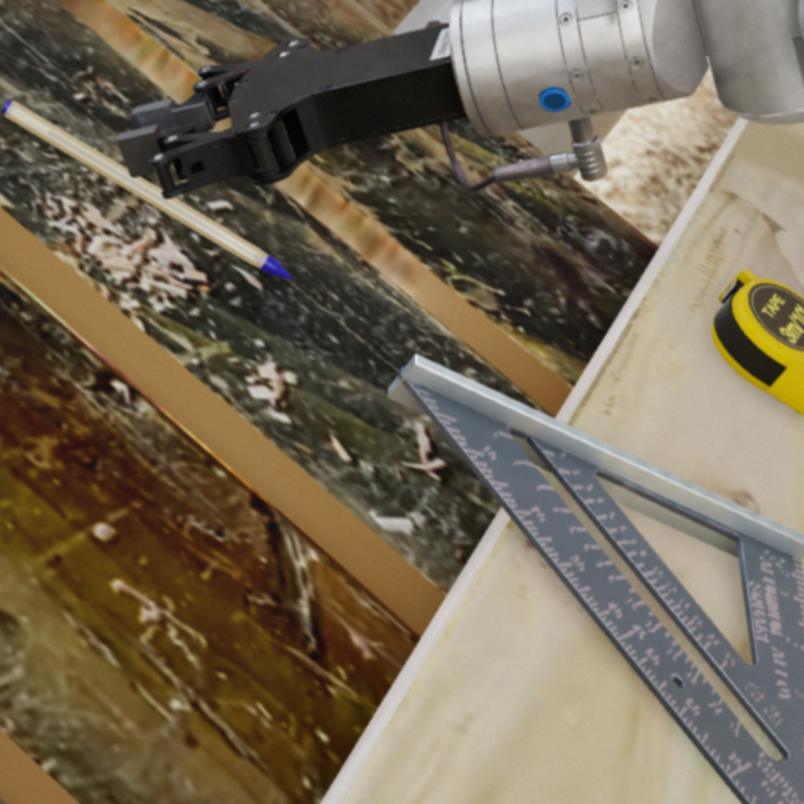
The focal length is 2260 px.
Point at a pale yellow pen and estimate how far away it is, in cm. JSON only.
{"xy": [12, 110], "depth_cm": 97.1}
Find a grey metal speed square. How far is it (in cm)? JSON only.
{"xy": [601, 470], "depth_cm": 87.8}
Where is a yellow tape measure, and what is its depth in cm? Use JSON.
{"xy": [787, 338], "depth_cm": 100.7}
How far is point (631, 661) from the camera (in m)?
0.81
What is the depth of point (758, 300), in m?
1.02
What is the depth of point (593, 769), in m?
0.76
